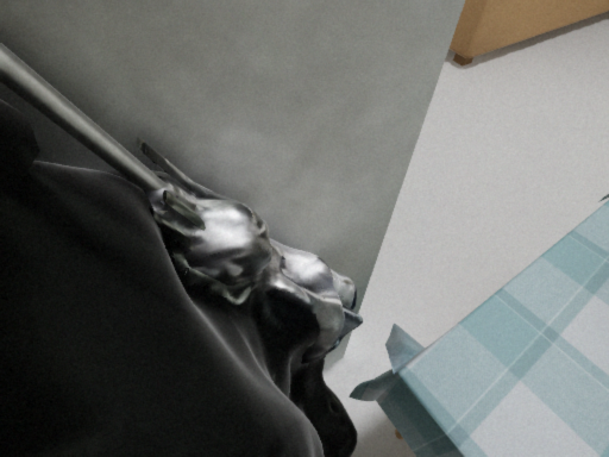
Let me know the depth of the silver umbrella at pixel column 290, row 273.
210 mm

Find the distance between the silver umbrella at pixel column 290, row 273 and the point at column 319, row 326.
39 mm

What's the depth to the point at column 319, row 326?
215 mm

